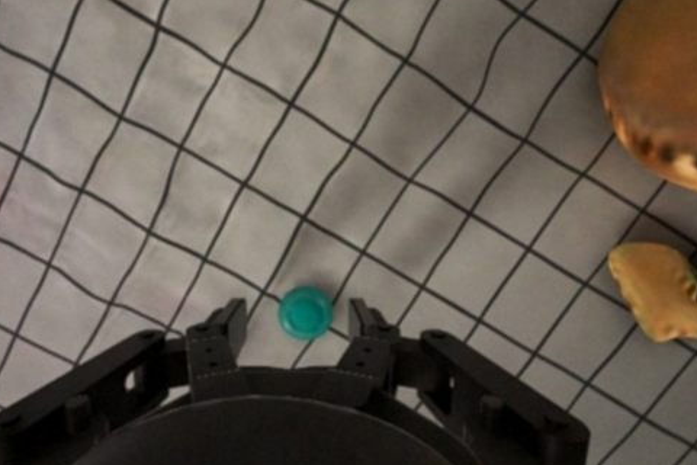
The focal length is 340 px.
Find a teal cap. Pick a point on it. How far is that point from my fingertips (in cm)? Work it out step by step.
Where the fingertips would meet: pixel (297, 320), depth: about 17.1 cm
Teal cap: pixel (305, 302), depth: about 18.2 cm
Ahead = object depth - fingertip depth = 18.2 - 17.1 = 1.1 cm
Right of the fingertips: about 0.4 cm
Down from the fingertips: about -0.6 cm
Total distance = sqrt(ahead^2 + right^2 + down^2) = sqrt(1.1^2 + 0.4^2 + (-0.6)^2) = 1.3 cm
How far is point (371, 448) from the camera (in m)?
0.04
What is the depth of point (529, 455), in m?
0.08
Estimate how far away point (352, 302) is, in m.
0.16
